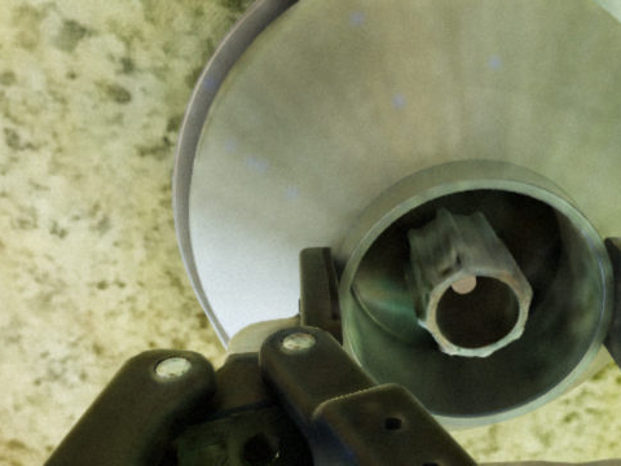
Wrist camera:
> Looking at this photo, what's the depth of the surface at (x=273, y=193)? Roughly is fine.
approximately 0.17 metres
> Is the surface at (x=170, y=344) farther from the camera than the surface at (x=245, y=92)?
yep
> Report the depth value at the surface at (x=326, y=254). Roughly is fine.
approximately 0.15 metres
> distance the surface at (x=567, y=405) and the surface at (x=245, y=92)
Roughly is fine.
approximately 0.17 metres
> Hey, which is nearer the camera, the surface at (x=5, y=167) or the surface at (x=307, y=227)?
the surface at (x=307, y=227)
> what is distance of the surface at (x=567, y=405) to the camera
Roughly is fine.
approximately 0.27 metres
